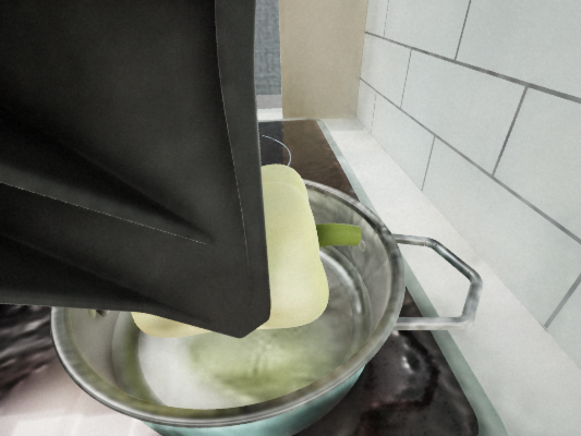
- camera to pixel 306,258 distance pls
I need it in millimeters. Format: JSON
- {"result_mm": 74}
- Is pixel 437,291 less than 70 mm from the camera? Format: JSON
- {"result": false}
- Which sits further from the lens, pixel 501,229 or pixel 22,343? Format: JSON
- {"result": "pixel 501,229"}
- Please tell me the depth of pixel 473,109 as seen from the camera. I need it in millimeters. Format: JSON
- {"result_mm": 140}
- From this vantage point, how far off is pixel 183,257 in millimeters? Format: JSON
- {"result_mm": 62}
- Report the depth value at pixel 508,197. I need it in millimeters. Format: JSON
- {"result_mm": 124}
